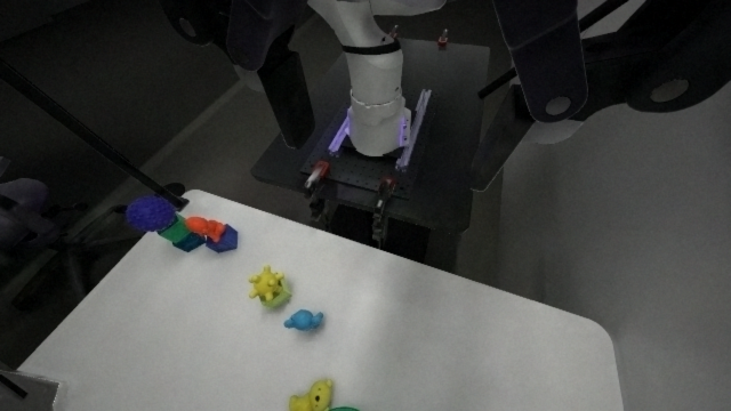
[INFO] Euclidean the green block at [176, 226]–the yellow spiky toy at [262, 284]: 11.8 in
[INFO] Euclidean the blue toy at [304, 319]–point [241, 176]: 56.3 in
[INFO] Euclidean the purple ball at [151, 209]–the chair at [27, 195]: 45.6 in
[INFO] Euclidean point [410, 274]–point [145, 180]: 29.3 in
